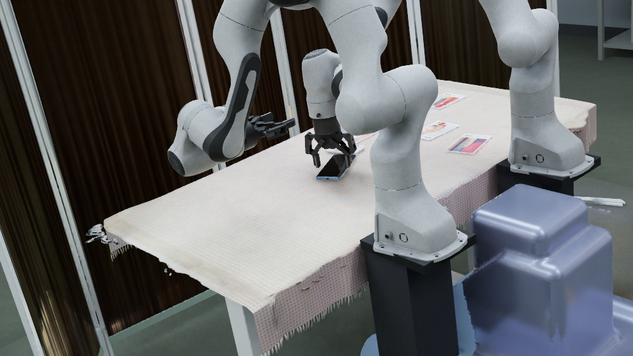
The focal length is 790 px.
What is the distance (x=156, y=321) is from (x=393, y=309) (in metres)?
1.33

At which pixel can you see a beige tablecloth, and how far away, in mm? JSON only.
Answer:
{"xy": [278, 211], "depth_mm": 2078}

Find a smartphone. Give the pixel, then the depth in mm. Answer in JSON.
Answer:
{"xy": [328, 171], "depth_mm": 2248}

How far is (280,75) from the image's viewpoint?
3.29 metres

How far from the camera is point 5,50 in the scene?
7.607ft

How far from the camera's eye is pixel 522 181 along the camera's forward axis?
6.786 feet

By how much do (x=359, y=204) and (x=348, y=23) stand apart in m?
0.56

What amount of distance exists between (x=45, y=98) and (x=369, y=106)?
4.300 ft

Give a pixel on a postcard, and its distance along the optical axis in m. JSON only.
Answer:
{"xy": [428, 130], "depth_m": 2.444}

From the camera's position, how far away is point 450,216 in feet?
5.70

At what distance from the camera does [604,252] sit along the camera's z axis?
5.942 ft

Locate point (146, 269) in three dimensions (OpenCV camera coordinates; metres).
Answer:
(-0.613, 0.330, 2.837)

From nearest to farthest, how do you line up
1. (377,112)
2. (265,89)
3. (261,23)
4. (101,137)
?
(377,112), (261,23), (101,137), (265,89)

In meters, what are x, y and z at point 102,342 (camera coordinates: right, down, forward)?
(-0.755, 0.582, 2.773)

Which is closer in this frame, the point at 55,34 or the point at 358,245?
the point at 358,245

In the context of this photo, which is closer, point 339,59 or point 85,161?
point 339,59

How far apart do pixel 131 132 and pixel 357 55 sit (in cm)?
126.5

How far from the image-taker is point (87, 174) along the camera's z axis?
262.5 cm

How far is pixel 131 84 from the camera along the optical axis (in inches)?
103.91

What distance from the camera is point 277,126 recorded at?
196.4 cm
